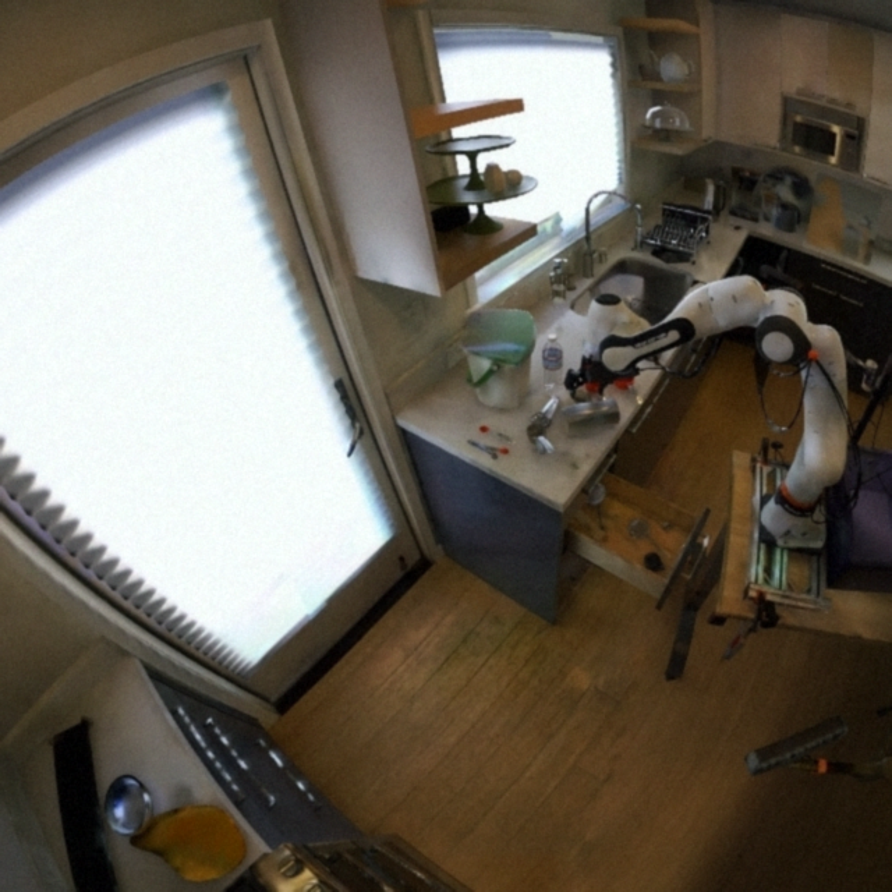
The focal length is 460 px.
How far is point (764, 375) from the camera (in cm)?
213.4
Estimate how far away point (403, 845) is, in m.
1.16
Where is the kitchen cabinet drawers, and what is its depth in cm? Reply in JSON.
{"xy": [611, 558], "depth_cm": 126.6}
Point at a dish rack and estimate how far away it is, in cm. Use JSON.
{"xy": [682, 227], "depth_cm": 214.6}
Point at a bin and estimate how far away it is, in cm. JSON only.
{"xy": [498, 346], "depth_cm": 127.2}
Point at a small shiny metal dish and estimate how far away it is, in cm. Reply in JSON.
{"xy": [131, 803], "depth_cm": 68.4}
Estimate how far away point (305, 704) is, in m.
1.71
